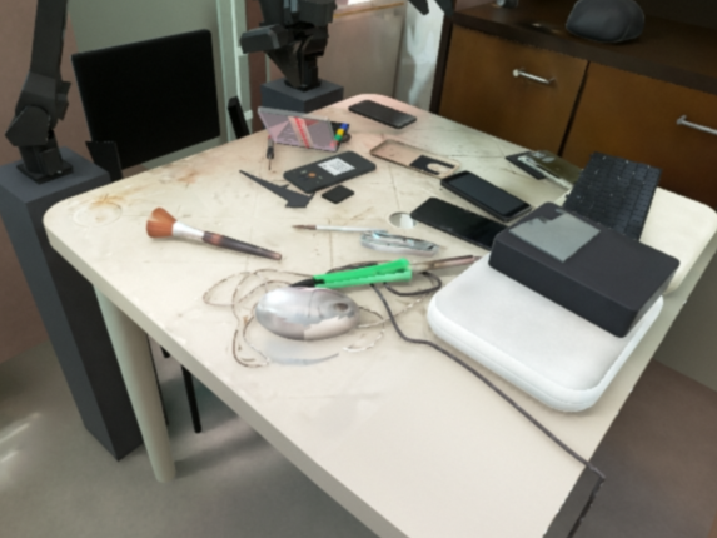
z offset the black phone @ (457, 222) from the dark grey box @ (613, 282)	0.23m
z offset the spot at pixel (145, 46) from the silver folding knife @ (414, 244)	0.30m
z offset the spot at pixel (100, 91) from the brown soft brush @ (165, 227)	0.31m
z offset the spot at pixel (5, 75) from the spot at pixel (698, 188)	0.16m
